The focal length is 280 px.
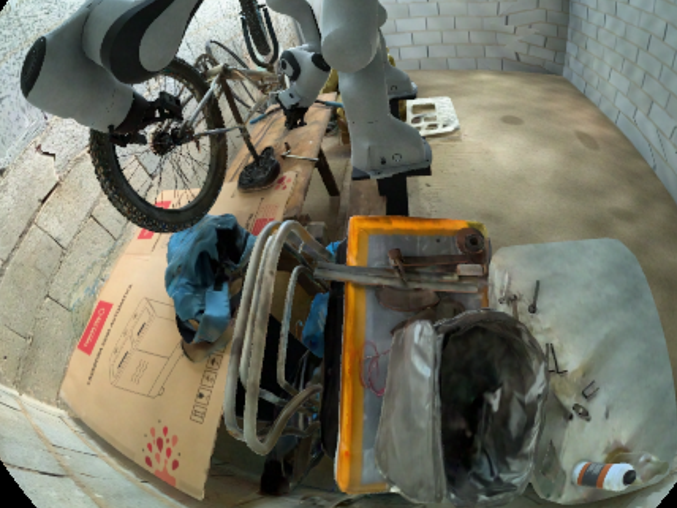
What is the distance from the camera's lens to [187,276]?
0.773 m

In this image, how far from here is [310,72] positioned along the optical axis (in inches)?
27.76

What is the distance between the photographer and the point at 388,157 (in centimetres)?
66.5

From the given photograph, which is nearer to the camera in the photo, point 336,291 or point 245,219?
point 336,291

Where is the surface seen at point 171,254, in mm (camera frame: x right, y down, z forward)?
(-581, 8, 874)

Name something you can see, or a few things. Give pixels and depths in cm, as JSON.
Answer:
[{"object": "upside-down bicycle", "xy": [203, 81], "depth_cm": 69.6}, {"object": "open fabric bag", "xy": [459, 402], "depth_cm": 53.2}, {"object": "blue bag", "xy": [190, 260], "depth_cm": 77.0}, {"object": "metal chair frames", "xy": [258, 317], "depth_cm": 49.3}, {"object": "grey metal rods", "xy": [342, 269], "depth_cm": 70.5}]

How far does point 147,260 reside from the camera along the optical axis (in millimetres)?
1011

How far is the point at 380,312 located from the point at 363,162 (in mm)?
375

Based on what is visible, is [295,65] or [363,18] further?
[295,65]

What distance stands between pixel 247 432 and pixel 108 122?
1.789 feet

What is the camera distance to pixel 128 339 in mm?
771

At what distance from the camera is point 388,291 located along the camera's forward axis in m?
0.685

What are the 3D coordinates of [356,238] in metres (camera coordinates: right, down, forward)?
(0.049, -0.043, 0.763)

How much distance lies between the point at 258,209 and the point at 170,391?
69.2cm

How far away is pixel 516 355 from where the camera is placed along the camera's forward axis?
1.783 ft

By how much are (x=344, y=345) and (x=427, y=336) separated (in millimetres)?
222

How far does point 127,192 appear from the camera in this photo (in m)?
0.498

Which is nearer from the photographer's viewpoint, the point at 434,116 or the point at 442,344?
the point at 442,344
